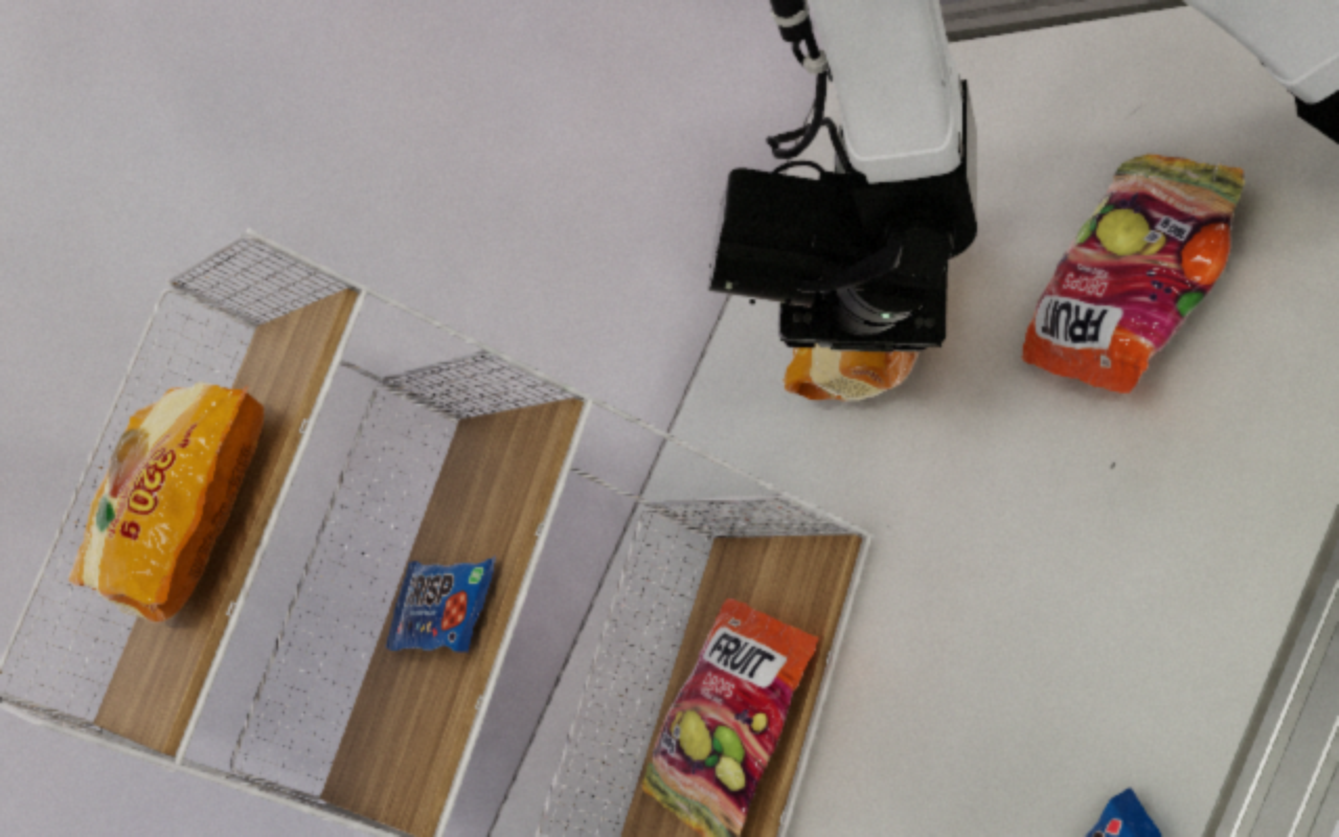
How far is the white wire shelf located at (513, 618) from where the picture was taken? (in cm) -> 98.5
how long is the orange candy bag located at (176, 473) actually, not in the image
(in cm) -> 14.0
